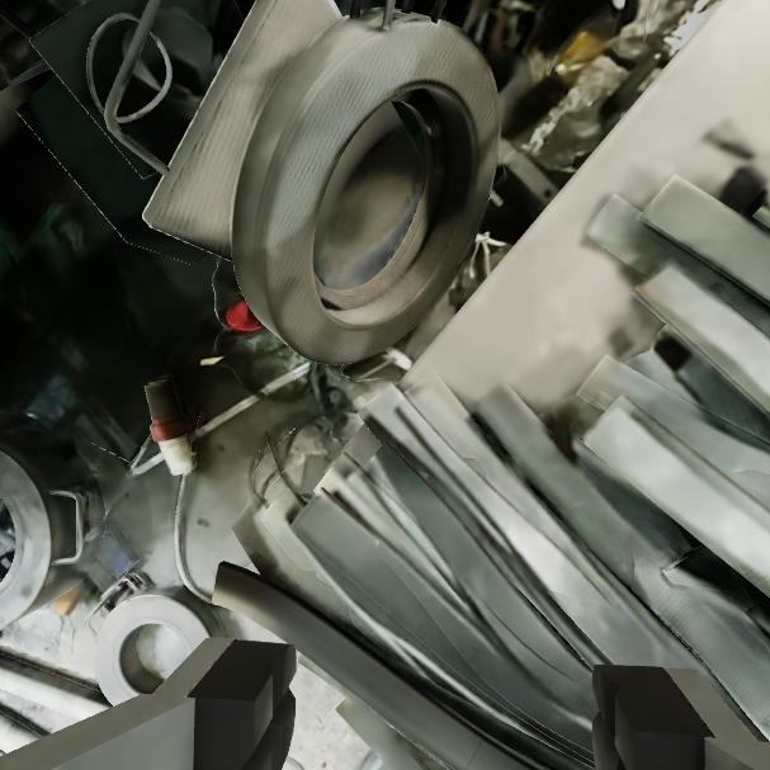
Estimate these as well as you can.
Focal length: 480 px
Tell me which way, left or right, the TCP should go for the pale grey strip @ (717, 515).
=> right
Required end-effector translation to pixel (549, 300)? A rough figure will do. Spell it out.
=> right six centimetres, up ten centimetres and forward twenty-two centimetres
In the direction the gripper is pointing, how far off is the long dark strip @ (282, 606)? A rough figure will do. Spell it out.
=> twenty centimetres
